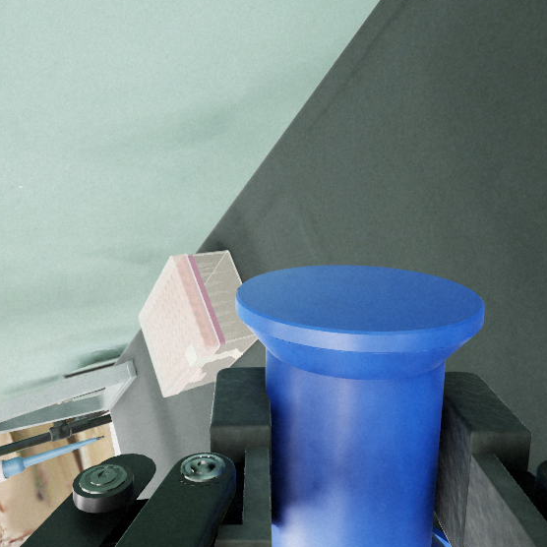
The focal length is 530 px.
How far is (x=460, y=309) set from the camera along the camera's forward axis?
0.209ft

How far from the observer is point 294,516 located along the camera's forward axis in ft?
0.227

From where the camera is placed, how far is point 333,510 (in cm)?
6.6

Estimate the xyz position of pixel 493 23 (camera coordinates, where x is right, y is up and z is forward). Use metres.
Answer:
(0.093, 0.106, 0.225)

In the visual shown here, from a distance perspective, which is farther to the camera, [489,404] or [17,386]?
[17,386]

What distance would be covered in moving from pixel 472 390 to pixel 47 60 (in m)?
0.627

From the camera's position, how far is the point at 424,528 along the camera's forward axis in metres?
0.070

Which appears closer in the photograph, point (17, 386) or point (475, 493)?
point (475, 493)

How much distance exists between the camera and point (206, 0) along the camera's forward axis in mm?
582

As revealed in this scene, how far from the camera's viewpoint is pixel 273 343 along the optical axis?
2.45 inches

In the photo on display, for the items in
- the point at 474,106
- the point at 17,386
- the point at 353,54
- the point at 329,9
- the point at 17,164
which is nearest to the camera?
the point at 474,106

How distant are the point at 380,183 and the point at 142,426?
1.777 ft

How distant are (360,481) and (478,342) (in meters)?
0.210

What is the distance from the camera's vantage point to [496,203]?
23.7 centimetres

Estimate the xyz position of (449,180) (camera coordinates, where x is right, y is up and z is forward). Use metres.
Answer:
(0.084, 0.045, 0.255)

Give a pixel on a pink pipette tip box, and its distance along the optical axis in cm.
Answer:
(178, 335), 42.4 cm

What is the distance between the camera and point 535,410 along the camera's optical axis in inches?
9.31

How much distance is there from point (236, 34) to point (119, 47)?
0.144 meters
